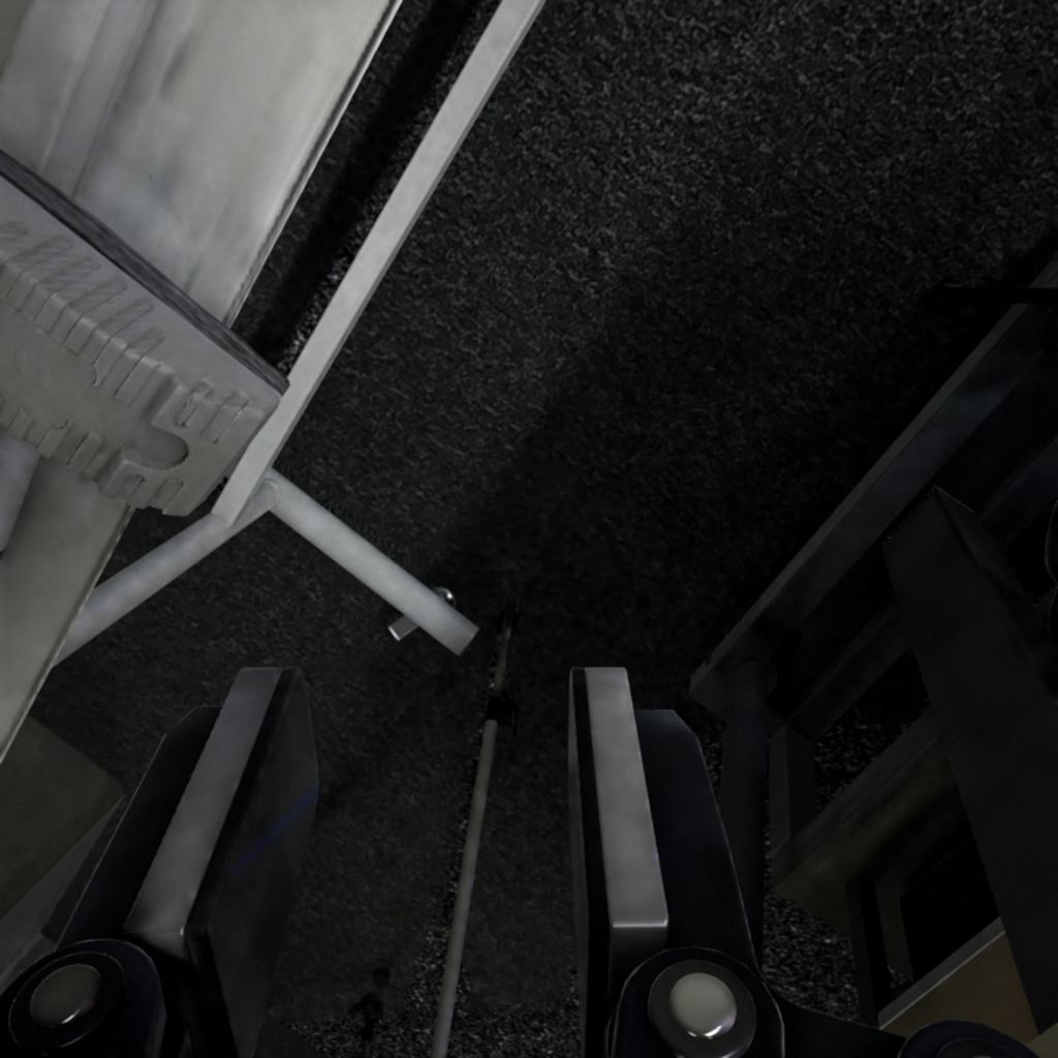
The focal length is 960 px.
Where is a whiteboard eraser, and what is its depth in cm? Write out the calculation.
Pixel: (156, 360)
Edge pixels: (10, 436), (151, 264)
Apparent size = sqrt((151 - 10)^2 + (436 - 264)^2) = 222 px
Physical size ≈ 7.6 cm
Distance from the camera = focal length * physical size / apparent size = 960 * 7.6 / 222 = 32.9 cm
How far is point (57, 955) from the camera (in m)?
0.074
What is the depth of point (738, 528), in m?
1.035
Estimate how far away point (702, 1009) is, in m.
0.068
